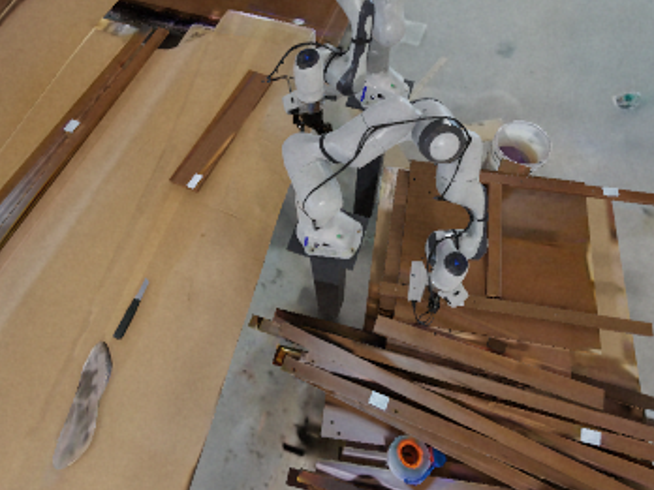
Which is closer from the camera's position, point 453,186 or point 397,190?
point 453,186

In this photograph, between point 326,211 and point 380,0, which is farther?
point 380,0

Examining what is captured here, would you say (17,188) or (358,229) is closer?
(358,229)

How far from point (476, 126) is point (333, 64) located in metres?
1.869

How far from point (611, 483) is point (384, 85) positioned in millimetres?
1526

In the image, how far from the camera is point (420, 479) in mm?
1236

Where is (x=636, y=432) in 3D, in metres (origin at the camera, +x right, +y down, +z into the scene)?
(1.004, 0.610, 1.246)

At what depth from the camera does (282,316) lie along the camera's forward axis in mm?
1452

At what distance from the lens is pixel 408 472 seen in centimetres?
124.7

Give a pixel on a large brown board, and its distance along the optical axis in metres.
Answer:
(545, 239), 1.529 metres

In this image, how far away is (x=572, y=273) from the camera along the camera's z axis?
1.471 meters

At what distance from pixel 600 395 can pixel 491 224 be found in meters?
0.687

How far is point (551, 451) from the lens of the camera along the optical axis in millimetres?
1224

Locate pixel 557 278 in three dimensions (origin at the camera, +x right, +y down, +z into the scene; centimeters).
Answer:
(87.7, 12.8, 146.4)

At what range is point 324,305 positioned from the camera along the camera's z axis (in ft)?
6.622

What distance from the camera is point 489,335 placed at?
1.387 meters

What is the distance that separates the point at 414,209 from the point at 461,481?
0.992m

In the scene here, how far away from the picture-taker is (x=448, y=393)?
1.320m
